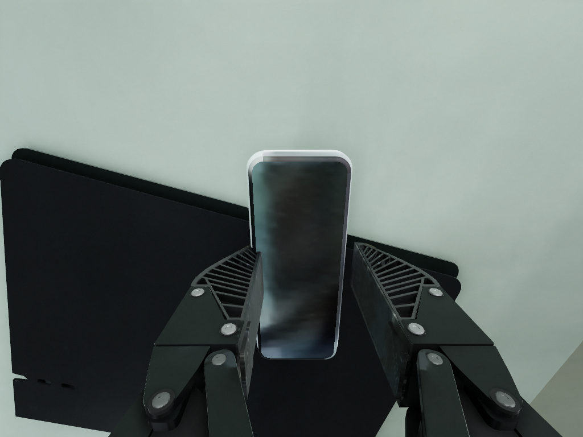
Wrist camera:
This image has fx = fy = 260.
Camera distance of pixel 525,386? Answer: 25.5 centimetres
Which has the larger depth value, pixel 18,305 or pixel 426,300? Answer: pixel 18,305
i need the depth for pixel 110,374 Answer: 22.0 centimetres
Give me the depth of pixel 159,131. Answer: 16.8 centimetres
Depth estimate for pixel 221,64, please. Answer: 15.5 centimetres
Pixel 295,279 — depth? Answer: 13.4 centimetres
